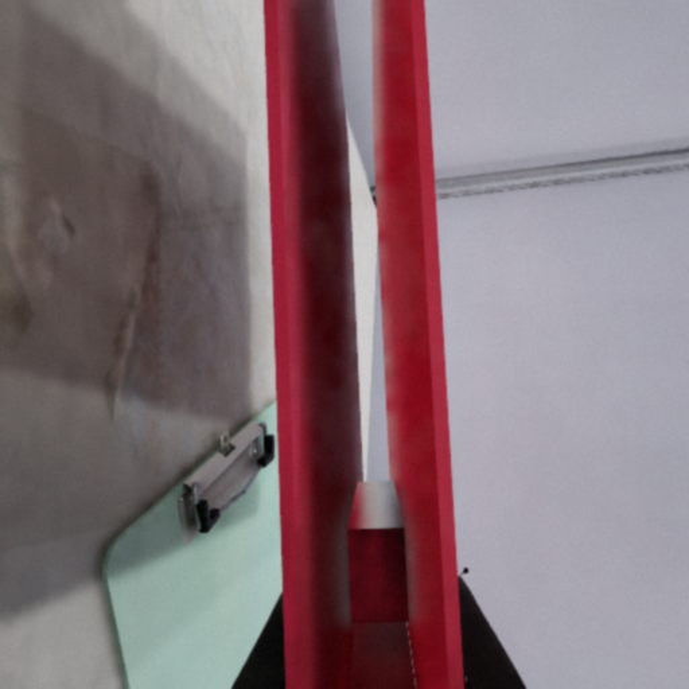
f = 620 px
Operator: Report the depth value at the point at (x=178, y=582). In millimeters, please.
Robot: 288
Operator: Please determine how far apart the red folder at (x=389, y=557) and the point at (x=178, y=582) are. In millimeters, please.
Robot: 158
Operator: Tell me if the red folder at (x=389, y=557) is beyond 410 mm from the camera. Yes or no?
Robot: no
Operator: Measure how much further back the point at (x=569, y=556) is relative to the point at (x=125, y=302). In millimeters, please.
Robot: 360
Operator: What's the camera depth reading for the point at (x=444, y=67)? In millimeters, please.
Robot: 694
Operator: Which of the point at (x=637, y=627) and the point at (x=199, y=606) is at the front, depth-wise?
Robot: point at (x=199, y=606)
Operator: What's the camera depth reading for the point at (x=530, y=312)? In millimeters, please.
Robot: 755
